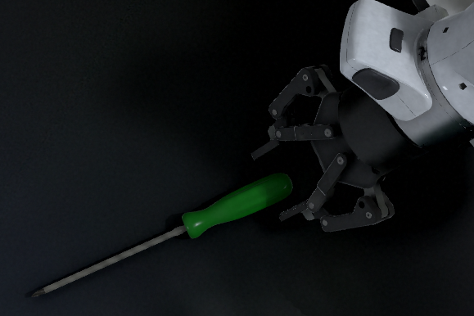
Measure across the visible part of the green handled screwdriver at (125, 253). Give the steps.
True span ≈ 25.2 cm
Opposite edges: (31, 296), (291, 180)
Span in the image = sqrt((291 - 31)^2 + (296 - 180)^2) = 285 px
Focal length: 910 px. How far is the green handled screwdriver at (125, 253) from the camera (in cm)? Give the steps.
Depth = focal length * true span / span in the image = 910 * 25.2 / 285 = 80.5 cm
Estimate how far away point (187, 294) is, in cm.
81.3
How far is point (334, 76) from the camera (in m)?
0.840
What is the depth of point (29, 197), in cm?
82.6
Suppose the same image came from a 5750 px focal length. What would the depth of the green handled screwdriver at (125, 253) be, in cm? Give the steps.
Depth = focal length * true span / span in the image = 5750 * 25.2 / 285 = 508.4 cm
